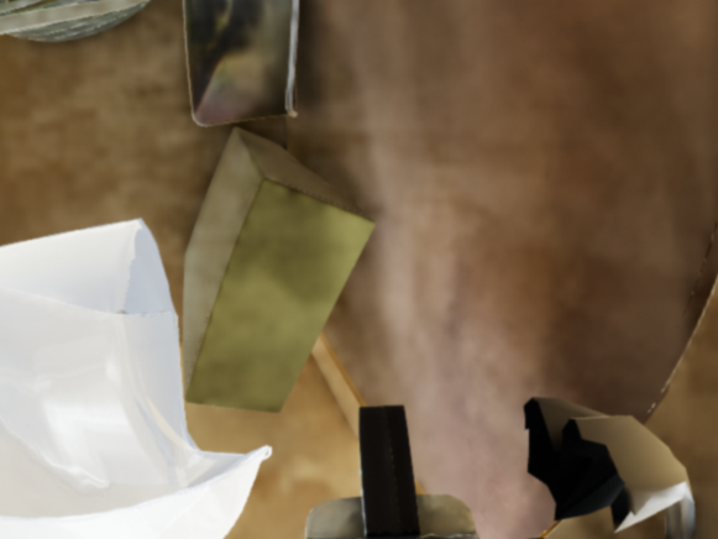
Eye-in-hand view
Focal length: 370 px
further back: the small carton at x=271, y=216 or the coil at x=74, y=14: The small carton.
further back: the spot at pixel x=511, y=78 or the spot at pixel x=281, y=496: The spot at pixel x=281, y=496.
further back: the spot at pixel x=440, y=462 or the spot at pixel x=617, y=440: The spot at pixel x=440, y=462.
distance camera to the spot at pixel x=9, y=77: 11.6 cm.
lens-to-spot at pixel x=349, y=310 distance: 16.4 cm.
